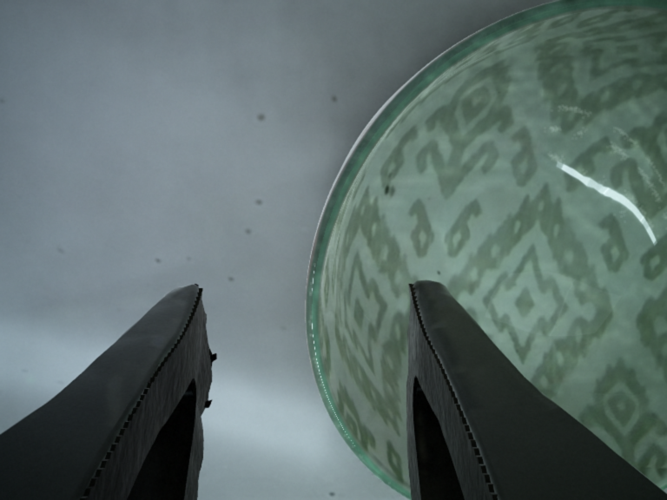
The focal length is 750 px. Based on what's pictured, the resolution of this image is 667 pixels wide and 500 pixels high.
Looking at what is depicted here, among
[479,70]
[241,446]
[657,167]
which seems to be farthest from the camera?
[241,446]

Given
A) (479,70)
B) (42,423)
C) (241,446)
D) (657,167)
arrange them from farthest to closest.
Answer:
(241,446), (657,167), (479,70), (42,423)

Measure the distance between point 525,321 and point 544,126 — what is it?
52 mm

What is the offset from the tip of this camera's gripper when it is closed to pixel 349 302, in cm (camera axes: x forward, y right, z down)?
(6.6, 0.7, 0.3)

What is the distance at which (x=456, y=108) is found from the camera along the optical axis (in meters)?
0.174

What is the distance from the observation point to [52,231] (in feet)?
0.608

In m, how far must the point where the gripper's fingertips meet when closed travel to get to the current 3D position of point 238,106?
0.090

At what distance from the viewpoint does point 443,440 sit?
0.317 ft

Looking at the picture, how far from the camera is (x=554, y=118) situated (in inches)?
7.20

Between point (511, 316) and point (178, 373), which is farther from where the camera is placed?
point (511, 316)

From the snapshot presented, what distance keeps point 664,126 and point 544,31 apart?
5.3 cm

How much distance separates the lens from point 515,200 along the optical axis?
0.194 m

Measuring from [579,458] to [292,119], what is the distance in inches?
5.49

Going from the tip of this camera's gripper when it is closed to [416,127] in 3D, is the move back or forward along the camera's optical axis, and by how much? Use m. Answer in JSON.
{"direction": "forward", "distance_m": 0.063}

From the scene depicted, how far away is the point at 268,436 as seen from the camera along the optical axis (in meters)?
0.216

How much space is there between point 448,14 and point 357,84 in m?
0.029

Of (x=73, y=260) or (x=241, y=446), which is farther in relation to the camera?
(x=241, y=446)

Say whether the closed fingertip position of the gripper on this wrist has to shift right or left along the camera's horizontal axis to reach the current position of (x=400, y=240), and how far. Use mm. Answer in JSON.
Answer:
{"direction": "right", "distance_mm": 20}

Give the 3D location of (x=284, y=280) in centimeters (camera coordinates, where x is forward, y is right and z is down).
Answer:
(20.2, -1.3, 0.8)

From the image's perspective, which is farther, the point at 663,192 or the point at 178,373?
the point at 663,192

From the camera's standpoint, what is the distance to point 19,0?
0.550 feet

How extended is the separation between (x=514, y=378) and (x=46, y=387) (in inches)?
6.12

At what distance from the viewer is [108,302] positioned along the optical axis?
7.64 inches

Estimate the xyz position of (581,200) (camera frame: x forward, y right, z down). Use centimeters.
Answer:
(19.5, 6.4, -1.3)

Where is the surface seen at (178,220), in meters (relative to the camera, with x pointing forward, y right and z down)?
(0.191, -0.039, -0.007)

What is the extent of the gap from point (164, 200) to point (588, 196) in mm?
108

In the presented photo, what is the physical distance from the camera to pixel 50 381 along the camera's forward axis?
19.8cm
